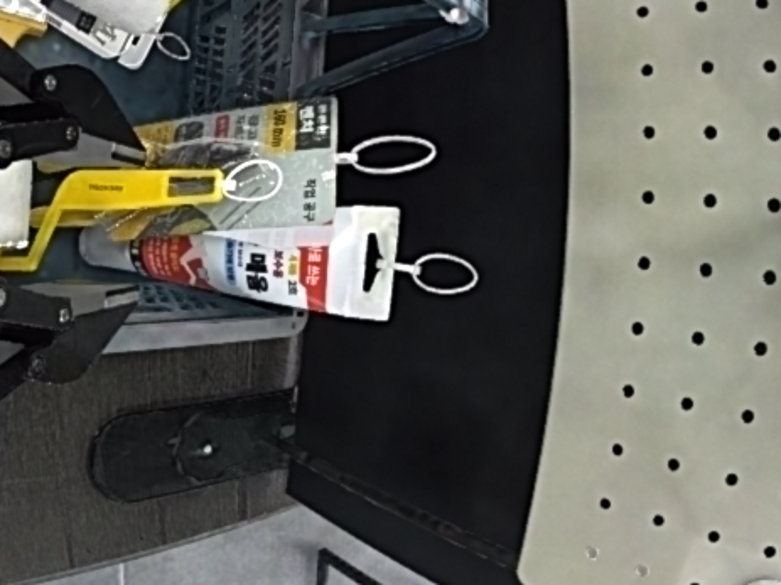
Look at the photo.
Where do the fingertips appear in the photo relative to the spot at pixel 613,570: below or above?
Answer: The fingertips appear above the spot at pixel 613,570 in the photo.
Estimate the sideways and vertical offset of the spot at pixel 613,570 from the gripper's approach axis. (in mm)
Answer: It's 206mm right and 166mm down.
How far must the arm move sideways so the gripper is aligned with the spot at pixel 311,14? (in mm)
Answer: 47mm right, more or less.
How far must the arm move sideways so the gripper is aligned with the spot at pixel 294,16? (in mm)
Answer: 35mm right, more or less.
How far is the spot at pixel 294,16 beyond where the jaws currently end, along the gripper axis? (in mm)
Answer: 134mm in the pointing direction.
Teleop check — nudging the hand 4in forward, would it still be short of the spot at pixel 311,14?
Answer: Yes.
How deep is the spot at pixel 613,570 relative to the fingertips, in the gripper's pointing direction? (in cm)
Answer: 6.8cm in the pointing direction.
